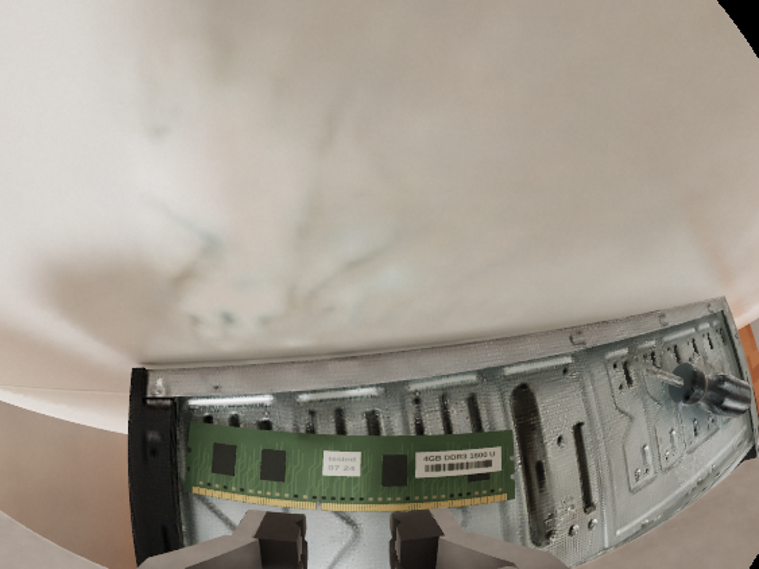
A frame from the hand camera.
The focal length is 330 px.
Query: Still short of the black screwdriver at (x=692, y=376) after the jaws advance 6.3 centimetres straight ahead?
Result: no
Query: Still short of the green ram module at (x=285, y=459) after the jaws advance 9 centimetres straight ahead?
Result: no
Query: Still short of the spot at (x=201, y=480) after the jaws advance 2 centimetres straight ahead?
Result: yes
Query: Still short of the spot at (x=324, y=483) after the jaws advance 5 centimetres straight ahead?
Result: no
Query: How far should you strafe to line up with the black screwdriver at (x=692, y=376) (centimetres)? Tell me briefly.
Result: Close to 18.7 centimetres to the right.
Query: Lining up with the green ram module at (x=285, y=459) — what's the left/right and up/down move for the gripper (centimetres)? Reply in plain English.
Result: Needs 2.3 centimetres to the left and 0.9 centimetres up to point at the green ram module at (x=285, y=459).
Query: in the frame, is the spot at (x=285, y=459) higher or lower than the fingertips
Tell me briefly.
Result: The spot at (x=285, y=459) is higher in the frame.
